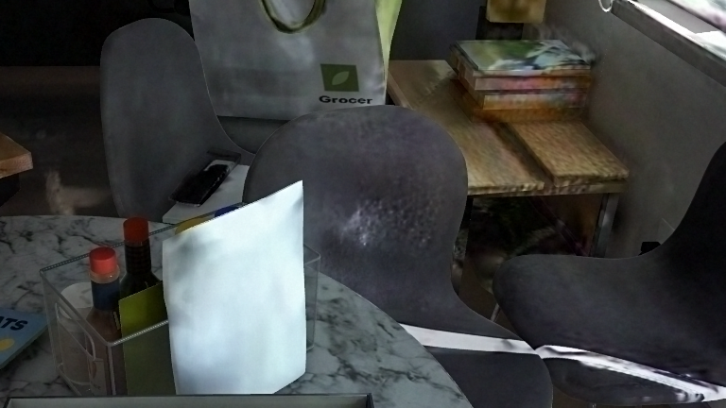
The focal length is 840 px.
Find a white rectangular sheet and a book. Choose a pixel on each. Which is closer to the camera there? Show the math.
White rectangular sheet: at (254, 305), depth ≈ 81.4 cm
Book: at (508, 56), depth ≈ 235.2 cm
Depths: 81.4 < 235.2
Closer to the camera: white rectangular sheet
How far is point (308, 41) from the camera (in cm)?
208.8
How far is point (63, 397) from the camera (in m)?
0.697
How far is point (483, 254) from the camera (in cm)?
242.2
